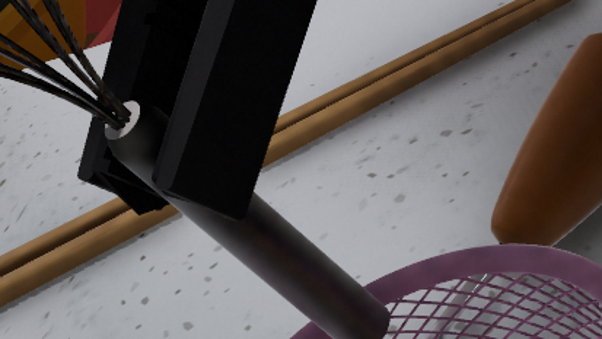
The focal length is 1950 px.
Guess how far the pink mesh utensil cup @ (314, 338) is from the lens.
36 centimetres

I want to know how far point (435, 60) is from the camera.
58 centimetres

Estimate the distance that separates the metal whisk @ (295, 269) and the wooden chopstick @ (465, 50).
27 centimetres

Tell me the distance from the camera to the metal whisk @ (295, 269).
31 centimetres

